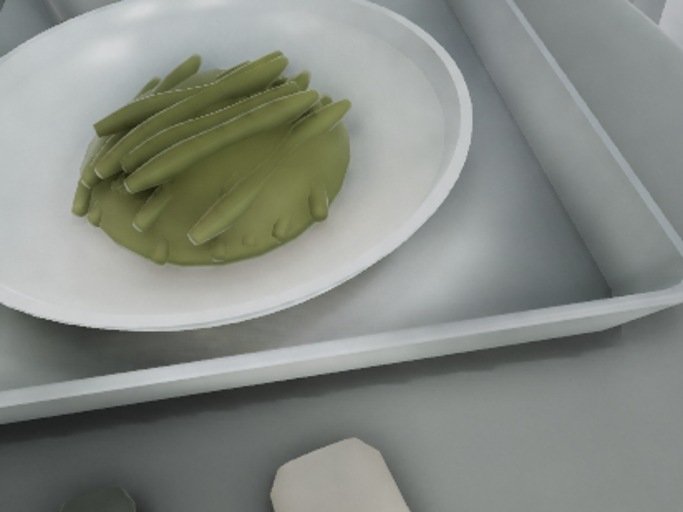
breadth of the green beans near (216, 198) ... 3.1 inches.
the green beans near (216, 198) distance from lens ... 7.1 inches.
